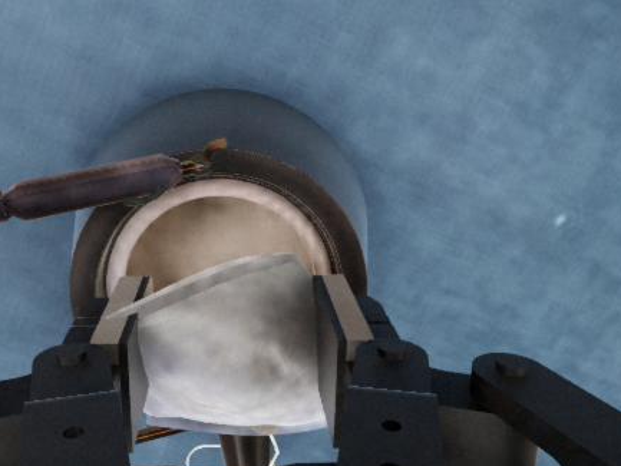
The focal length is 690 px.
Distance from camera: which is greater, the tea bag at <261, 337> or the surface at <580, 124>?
Probably the surface at <580, 124>.
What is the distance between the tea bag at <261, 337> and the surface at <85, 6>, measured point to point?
Looks like 12.7cm.
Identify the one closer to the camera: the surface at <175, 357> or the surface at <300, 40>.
The surface at <175, 357>, by the look of it.
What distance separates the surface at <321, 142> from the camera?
21.1cm from the camera.
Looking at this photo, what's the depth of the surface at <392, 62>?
Approximately 22.4cm.
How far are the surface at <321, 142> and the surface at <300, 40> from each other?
~3.5cm
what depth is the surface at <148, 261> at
It's about 23.0cm away.
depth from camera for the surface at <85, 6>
Roughly 20.9cm from the viewpoint.
